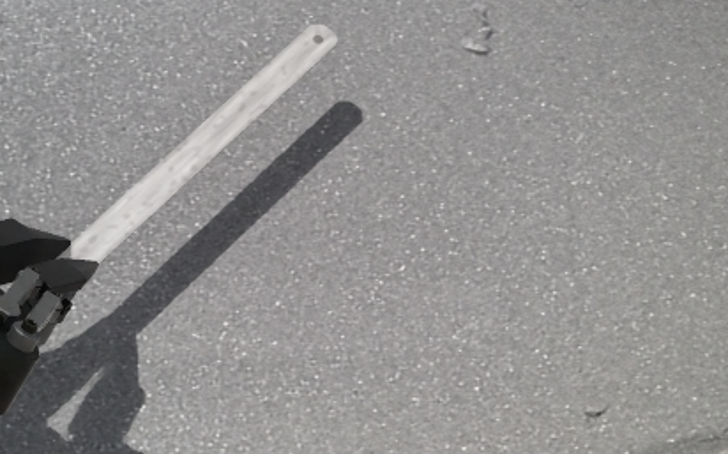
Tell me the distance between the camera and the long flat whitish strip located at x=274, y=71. ~114.3cm
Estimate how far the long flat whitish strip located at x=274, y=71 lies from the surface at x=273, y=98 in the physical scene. ~1.3cm
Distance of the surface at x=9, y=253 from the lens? ~104.2cm
